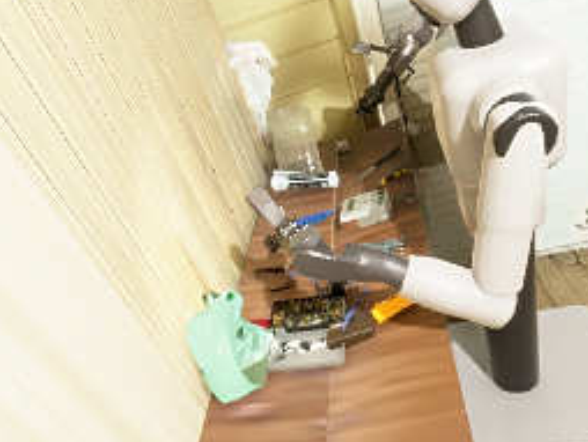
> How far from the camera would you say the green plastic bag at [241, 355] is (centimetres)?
101.2 centimetres.
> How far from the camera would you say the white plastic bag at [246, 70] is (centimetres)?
174.7 centimetres.
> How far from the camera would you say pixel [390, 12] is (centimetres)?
172.7 centimetres.
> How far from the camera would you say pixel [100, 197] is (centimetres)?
79.6 centimetres.
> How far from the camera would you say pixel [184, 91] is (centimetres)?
131.0 centimetres.
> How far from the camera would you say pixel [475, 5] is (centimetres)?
80.4 centimetres.
